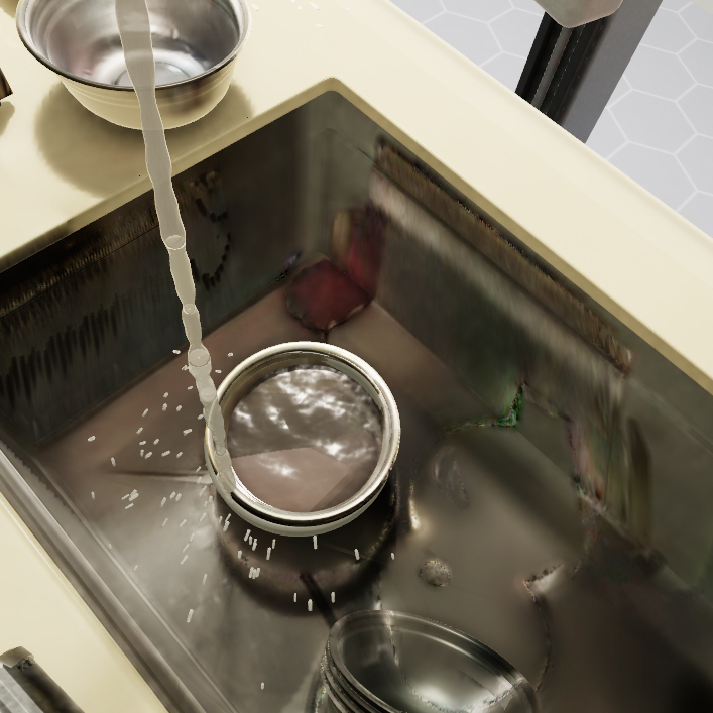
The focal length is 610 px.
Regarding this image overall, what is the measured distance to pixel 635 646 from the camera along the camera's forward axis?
0.518m

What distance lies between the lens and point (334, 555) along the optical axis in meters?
0.534

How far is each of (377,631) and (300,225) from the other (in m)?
0.382

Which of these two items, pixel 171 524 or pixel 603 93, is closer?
pixel 171 524

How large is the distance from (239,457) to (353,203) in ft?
0.831

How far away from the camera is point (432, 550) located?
1.779 feet

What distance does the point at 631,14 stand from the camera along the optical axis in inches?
30.43

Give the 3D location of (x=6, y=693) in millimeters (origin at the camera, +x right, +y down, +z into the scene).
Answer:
(-113, 110, 206)

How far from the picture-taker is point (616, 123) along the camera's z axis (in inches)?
67.45

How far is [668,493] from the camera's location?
488 millimetres

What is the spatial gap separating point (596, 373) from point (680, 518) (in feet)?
0.495

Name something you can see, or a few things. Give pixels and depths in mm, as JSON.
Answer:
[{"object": "metal bowl", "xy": [387, 456], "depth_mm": 491}]

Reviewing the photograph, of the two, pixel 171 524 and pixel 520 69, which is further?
pixel 520 69

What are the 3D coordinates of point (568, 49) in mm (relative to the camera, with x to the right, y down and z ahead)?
(292, -423, 835)

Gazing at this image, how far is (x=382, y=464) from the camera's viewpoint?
0.494m

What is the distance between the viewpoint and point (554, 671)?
0.504 m

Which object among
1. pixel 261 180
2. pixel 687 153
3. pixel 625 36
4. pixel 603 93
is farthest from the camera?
pixel 687 153
